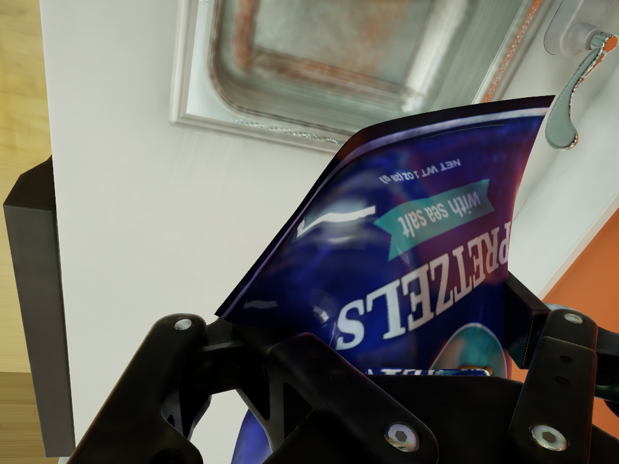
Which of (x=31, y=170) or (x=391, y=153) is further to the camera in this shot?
(x=31, y=170)

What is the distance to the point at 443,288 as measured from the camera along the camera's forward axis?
0.356 feet

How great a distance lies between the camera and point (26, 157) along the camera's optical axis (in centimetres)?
125.2

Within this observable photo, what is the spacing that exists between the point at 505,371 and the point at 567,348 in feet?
0.181

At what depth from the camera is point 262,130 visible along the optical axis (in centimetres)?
43.9

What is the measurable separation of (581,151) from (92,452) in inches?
23.18

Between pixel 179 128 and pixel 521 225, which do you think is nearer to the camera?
pixel 179 128

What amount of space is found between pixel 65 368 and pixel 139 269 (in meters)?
0.273

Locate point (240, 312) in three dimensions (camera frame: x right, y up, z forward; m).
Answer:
(-0.016, -0.019, 0.094)

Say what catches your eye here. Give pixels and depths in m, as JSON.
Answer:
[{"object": "faucet handle", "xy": [563, 126], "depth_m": 0.399}]

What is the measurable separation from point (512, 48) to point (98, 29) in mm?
420

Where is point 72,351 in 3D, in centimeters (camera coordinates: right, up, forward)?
(-35.5, -18.0, 59.1)

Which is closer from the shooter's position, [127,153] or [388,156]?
[388,156]

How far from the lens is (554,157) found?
532 millimetres

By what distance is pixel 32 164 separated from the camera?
1.268 m

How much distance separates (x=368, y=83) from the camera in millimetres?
539

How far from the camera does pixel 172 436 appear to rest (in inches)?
2.82

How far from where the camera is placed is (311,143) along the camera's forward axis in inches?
17.99
